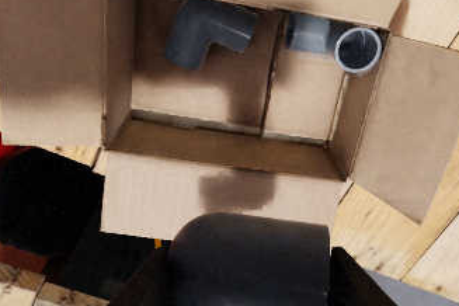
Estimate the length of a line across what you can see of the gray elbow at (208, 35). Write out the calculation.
Real size ≈ 4.5 cm
Edges: (174, 22), (244, 49)
Size in pixels = √((244 − 174)² + (49 − 22)²) = 75 px
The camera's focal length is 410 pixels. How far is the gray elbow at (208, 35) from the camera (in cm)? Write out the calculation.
Depth = focal length × real size / size in pixels = 410 × 4.5 / 75 = 24.6 cm
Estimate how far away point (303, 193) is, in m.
0.263
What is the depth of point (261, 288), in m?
0.107
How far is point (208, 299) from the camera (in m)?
0.111
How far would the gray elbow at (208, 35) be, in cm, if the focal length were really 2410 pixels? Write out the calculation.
Depth = focal length × real size / size in pixels = 2410 × 4.5 / 75 = 144.6 cm
